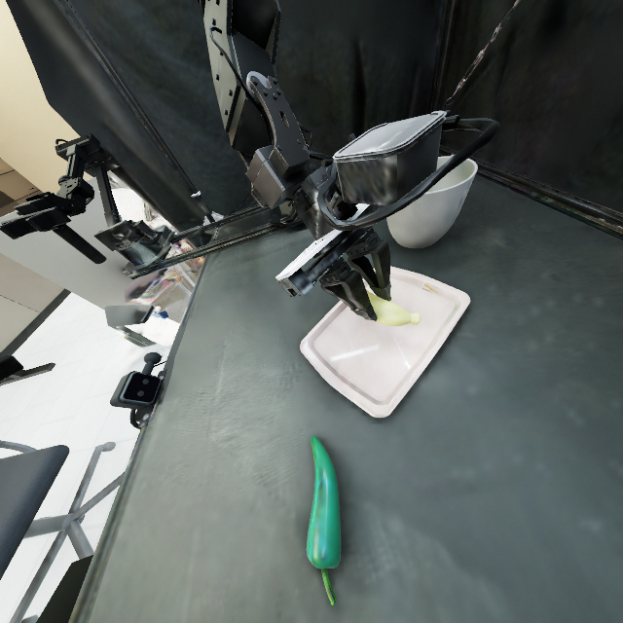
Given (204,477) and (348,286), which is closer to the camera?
(348,286)

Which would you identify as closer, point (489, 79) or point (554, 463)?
point (554, 463)

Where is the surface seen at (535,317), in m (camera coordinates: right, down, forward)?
(0.279, 0.008, 0.238)

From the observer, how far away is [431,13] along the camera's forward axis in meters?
0.435

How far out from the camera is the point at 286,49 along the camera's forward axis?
503 mm

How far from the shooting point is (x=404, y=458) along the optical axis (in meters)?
0.193

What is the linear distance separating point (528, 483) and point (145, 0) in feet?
3.277

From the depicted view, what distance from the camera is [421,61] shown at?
487 millimetres

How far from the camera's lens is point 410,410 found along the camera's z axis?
21.6 centimetres

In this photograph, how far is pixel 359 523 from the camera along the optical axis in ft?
0.575

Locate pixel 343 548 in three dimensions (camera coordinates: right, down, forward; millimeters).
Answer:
(28, 209, 169)

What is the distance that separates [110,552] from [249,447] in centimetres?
17.7

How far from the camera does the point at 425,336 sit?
0.850 feet

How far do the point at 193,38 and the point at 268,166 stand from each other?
0.675m

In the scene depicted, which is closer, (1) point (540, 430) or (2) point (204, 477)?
(1) point (540, 430)

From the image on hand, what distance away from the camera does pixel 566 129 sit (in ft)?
1.038

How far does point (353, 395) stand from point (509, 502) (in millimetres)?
146

